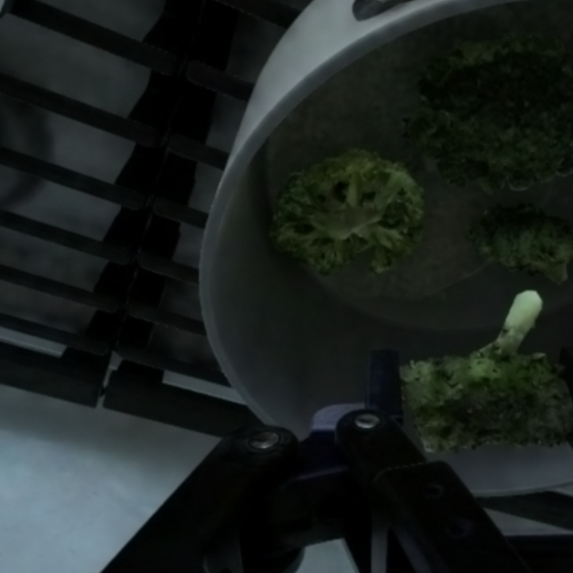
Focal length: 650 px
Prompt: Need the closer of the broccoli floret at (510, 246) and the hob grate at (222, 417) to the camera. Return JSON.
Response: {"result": "broccoli floret"}

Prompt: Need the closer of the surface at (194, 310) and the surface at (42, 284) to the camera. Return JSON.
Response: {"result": "surface at (42, 284)"}

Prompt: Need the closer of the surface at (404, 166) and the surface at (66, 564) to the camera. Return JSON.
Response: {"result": "surface at (404, 166)"}

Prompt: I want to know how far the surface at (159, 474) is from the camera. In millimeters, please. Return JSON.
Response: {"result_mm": 455}

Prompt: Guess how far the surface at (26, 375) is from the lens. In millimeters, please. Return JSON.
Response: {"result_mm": 403}

